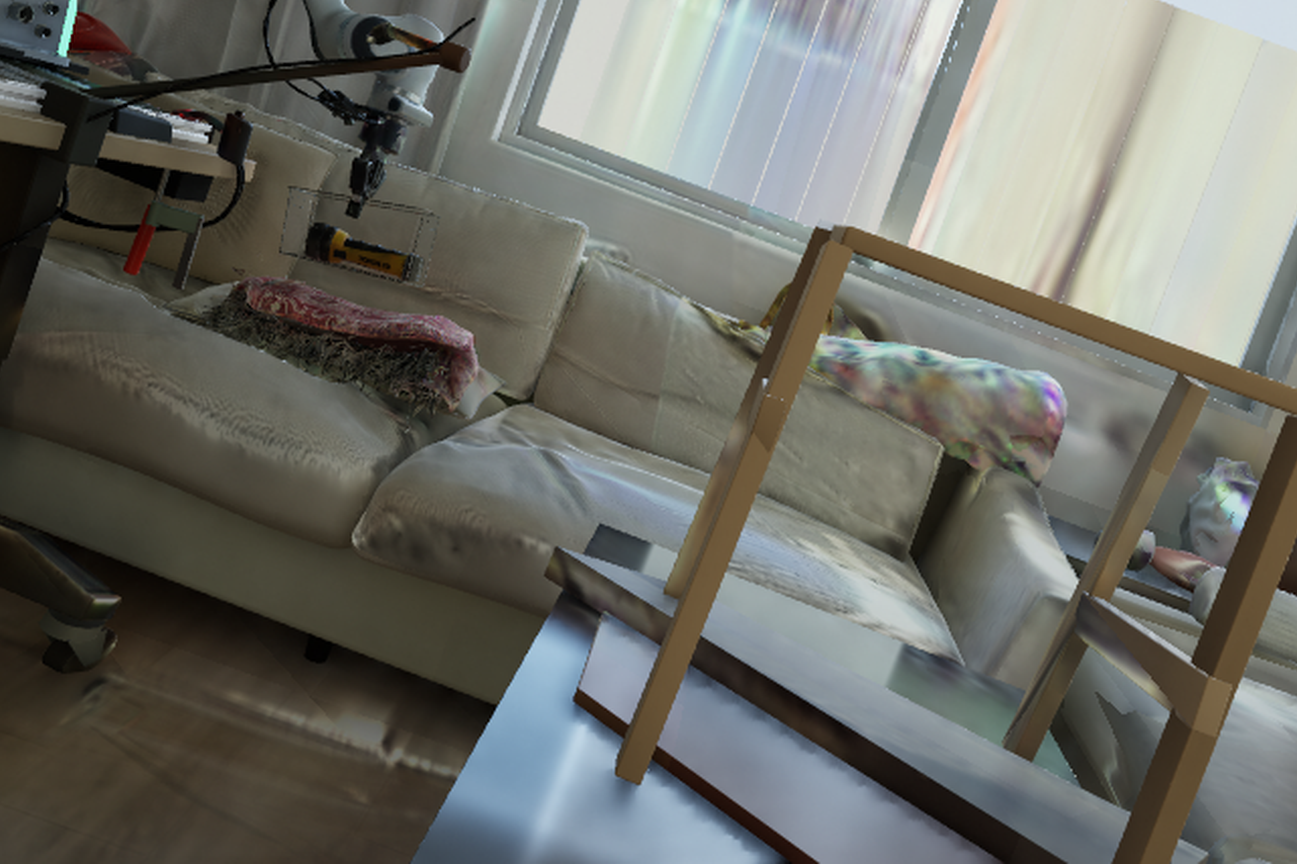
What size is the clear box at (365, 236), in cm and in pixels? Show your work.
True size ≈ 25.3 cm
Edges: (285, 220), (432, 250)
Apparent size = √((432 - 285)² + (250 - 220)²) = 150 px
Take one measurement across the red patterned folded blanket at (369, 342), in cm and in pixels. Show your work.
True size ≈ 43.6 cm
Edges: (233, 288), (471, 383)
Apparent size = √((471 - 233)² + (383 - 288)²) = 256 px
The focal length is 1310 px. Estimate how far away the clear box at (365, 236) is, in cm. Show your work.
Depth = focal length · true size / apparent size = 1310 · 25.3 / 150 = 221.0 cm
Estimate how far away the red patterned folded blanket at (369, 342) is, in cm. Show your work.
Depth = focal length · true size / apparent size = 1310 · 43.6 / 256 = 223.1 cm
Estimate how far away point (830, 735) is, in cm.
121.2
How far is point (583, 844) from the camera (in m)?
0.91
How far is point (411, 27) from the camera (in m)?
2.21
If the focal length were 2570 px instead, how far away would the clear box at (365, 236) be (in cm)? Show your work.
Depth = focal length · true size / apparent size = 2570 · 25.3 / 150 = 433.5 cm
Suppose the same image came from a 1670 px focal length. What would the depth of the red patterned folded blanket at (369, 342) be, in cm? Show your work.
Depth = focal length · true size / apparent size = 1670 · 43.6 / 256 = 284.4 cm
